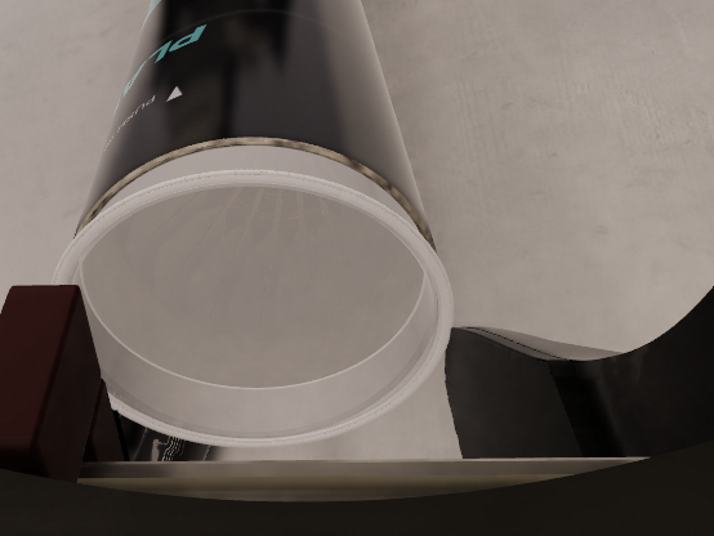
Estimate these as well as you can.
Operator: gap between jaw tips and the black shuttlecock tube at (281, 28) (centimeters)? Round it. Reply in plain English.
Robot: 6 centimeters from the fingertips.
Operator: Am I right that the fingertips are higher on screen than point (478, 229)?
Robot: No.
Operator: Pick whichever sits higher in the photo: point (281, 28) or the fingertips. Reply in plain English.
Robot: Point (281, 28) is higher in the photo.
